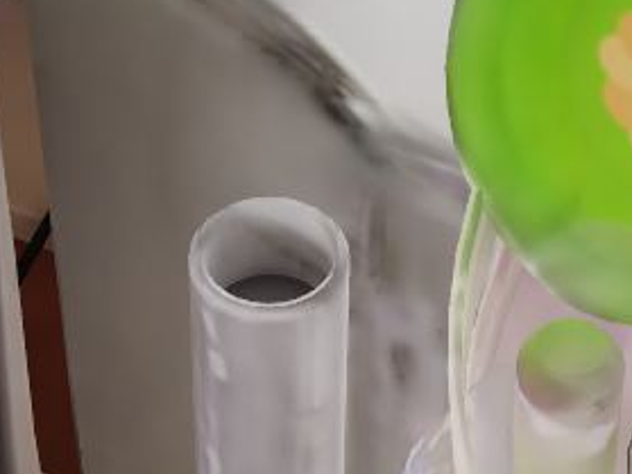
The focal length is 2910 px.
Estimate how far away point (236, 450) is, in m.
0.842
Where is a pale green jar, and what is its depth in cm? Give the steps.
Position in the image: (549, 413)
Edge pixels: (512, 428), (618, 436)
Span in pixels = sqrt((618 - 512)**2 + (436 - 428)**2) = 106 px
Real span ~ 2.6 cm
Distance from the camera = focal length * real span / span in pixels = 2910 * 2.6 / 106 = 71.4 cm
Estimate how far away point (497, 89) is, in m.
0.738
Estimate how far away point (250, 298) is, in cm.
83.5
